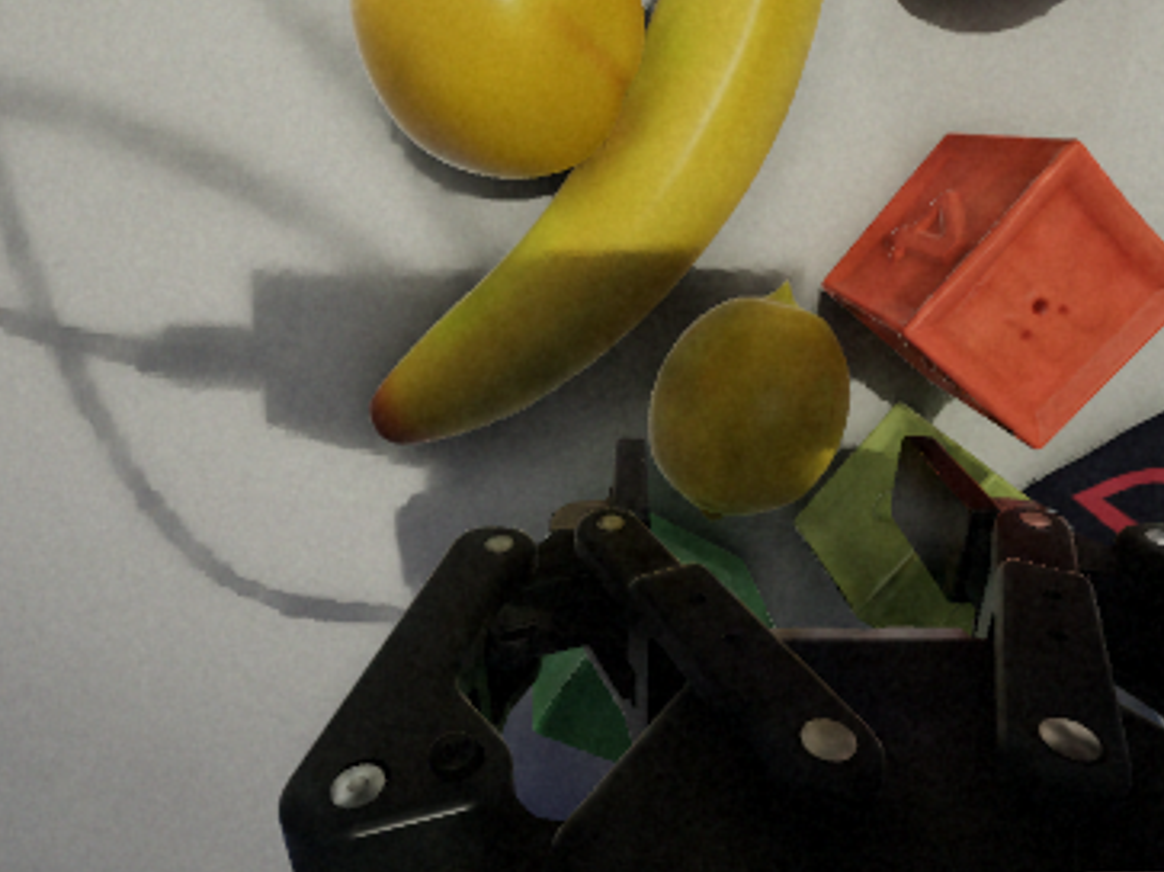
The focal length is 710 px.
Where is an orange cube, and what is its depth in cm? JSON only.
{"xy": [1011, 315], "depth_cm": 16.6}
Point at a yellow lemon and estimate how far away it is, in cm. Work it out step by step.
Pixel: (774, 408)
Edge pixels: (673, 484), (830, 327)
Size in the image = sqrt((830 - 673)^2 + (484 - 327)^2) = 222 px
True size: about 5.6 cm
Distance = focal length * true size / size in the image = 710 * 5.6 / 222 = 17.9 cm
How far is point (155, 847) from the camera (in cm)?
26.2
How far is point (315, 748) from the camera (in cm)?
7.8
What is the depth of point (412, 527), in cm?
22.4
